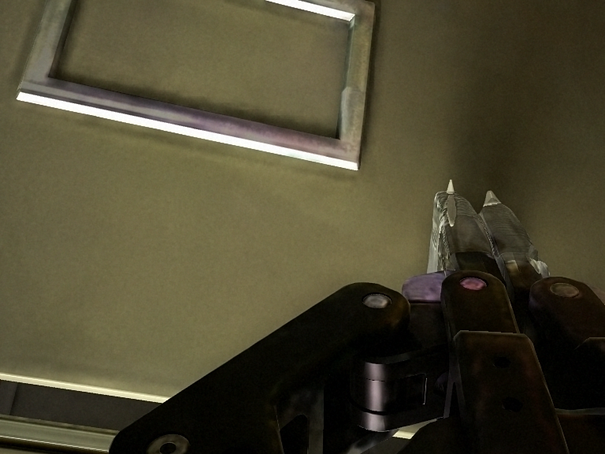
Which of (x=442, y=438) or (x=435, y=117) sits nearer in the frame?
(x=442, y=438)

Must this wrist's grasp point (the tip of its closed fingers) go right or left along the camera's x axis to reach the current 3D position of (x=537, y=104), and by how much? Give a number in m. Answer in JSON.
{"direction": "right", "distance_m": 0.027}

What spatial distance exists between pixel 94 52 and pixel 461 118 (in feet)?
0.333

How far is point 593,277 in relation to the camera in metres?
0.182

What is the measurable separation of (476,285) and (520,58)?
0.352ft

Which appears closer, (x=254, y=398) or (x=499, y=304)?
(x=254, y=398)

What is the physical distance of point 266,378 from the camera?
0.326 ft

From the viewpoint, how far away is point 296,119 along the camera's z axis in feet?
0.589

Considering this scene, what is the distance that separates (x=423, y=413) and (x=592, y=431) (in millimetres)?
33

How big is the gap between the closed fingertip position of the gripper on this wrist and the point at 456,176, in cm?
2.4

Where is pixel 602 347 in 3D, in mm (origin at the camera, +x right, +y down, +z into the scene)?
(44, 18, 99)

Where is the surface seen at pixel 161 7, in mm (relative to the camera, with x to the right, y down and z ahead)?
(-38, -60, 183)

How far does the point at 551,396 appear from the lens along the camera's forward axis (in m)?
0.115

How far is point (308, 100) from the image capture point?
182 millimetres

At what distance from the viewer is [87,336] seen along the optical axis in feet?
0.491

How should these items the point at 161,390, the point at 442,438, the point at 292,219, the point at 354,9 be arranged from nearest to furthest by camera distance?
the point at 442,438 → the point at 161,390 → the point at 292,219 → the point at 354,9

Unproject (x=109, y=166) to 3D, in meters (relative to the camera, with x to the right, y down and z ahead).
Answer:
(-0.047, -0.015, 0.164)

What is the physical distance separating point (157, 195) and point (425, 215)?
70 mm

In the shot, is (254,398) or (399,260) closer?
(254,398)

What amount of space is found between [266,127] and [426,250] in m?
0.052

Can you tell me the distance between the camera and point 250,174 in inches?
6.74

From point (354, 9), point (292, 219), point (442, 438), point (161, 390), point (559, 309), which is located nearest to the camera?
point (442, 438)

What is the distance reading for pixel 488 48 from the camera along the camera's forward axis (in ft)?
0.663

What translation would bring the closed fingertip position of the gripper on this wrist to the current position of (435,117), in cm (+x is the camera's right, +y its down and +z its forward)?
(-0.5, -3.6, 2.0)

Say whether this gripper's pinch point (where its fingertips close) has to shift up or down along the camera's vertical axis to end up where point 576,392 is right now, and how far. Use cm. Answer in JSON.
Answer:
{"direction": "down", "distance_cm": 2.1}

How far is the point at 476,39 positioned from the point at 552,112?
31 millimetres

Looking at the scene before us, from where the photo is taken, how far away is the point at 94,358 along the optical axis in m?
0.148
